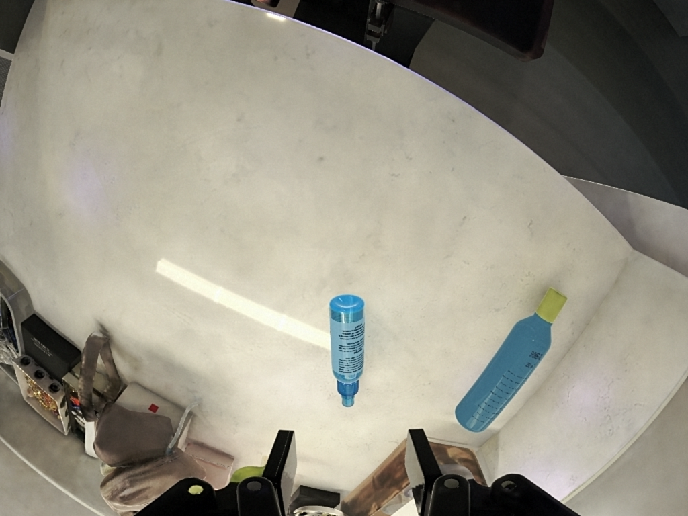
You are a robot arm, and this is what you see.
How far left or right of the fingertips is the taupe cloth bag at (143, 447), in cm?
Answer:
Left: 21.3 centimeters.
To point the jaws dead-on at the blue bottle at (345, 307), how much should they move horizontally and vertically in the tool frame, in cm?
Answer:
Left: 0.2 centimeters, then up: 4.5 centimeters.
Straight-line distance, gripper fingertips to point (102, 143), in cm?
Answer:
32.8 centimeters.
